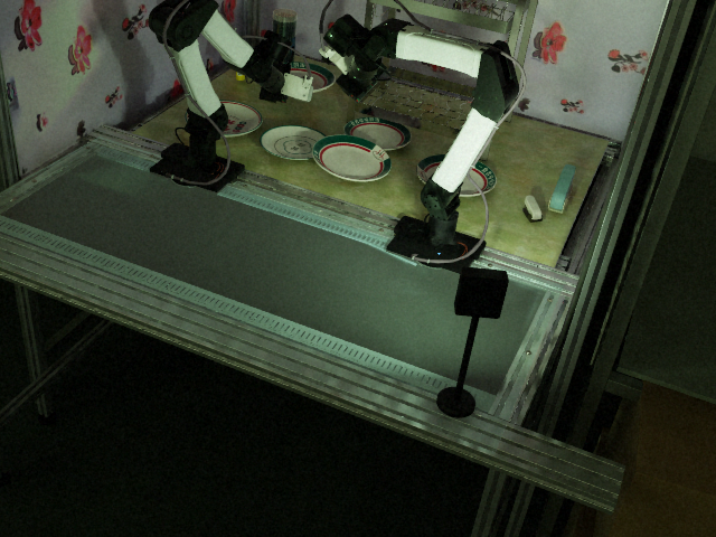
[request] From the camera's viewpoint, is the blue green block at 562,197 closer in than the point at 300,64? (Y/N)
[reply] Y
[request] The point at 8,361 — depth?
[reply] 2.58 m
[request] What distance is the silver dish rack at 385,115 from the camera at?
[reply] 2.28 m
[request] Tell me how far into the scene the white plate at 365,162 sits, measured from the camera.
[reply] 2.15 m
